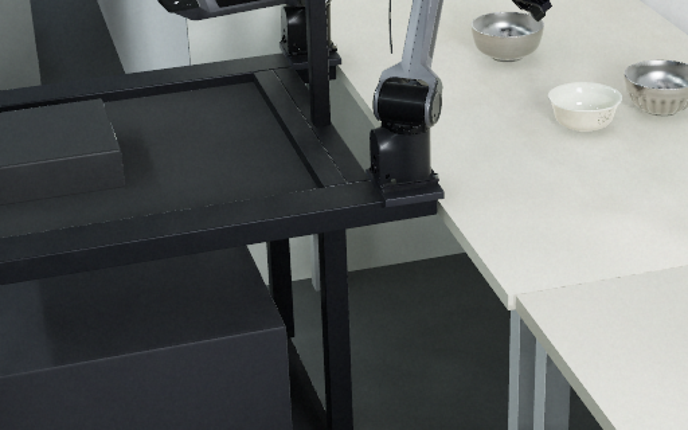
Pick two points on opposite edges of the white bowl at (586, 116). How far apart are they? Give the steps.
Real size ≈ 10.9 cm
Opposite edges: (552, 106), (616, 106)
Size in the image = 616 − 552 = 64 px
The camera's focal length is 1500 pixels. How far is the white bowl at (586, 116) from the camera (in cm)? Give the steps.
Depth = focal length × real size ÷ size in the image = 1500 × 10.9 ÷ 64 = 255.5 cm
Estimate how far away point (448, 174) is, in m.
2.463
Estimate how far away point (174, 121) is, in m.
2.699
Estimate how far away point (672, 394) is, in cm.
188.2
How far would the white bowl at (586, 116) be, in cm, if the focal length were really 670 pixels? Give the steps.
Depth = focal length × real size ÷ size in the image = 670 × 10.9 ÷ 64 = 114.1 cm
